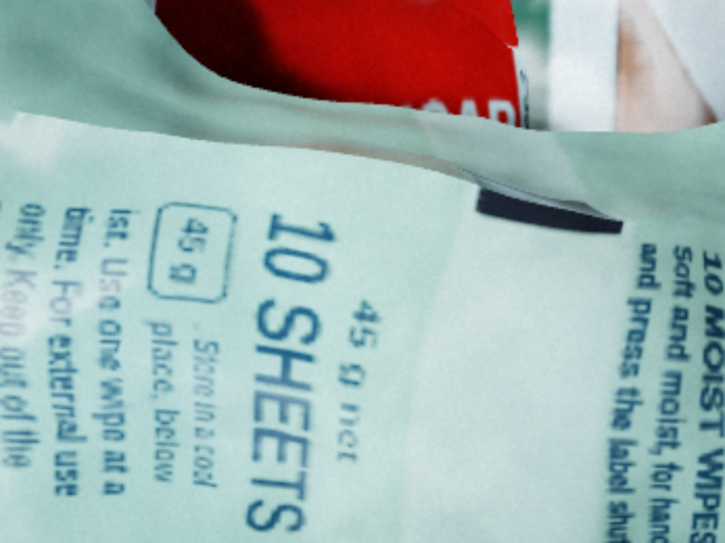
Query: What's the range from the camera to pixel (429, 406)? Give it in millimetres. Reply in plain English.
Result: Roughly 73 mm from the viewpoint.
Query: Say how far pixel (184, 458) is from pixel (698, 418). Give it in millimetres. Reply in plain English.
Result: Straight line: 35 mm.
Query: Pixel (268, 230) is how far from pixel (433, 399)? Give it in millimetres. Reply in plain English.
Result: They're about 15 mm apart.
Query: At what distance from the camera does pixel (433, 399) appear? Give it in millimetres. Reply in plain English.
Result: It's 73 mm away.
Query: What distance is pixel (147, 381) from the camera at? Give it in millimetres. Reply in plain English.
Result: Close to 74 mm.
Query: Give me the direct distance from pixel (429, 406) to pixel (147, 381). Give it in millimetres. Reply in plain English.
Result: It's about 18 mm.
